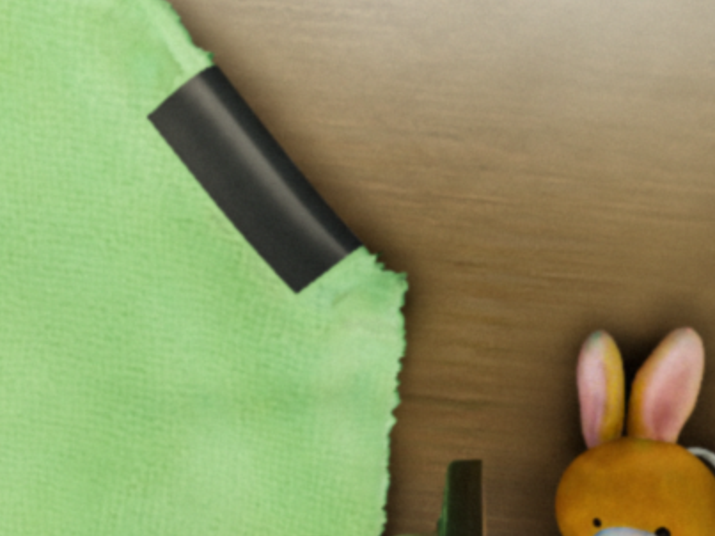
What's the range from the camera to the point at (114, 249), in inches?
7.3 inches
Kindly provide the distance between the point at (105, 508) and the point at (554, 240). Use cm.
12.3 centimeters
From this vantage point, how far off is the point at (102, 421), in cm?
19.5 centimeters
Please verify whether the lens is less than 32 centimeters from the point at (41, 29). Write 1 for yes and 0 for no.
1
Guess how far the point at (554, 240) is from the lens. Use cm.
17.4 centimeters
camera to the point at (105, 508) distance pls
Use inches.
7.7 inches
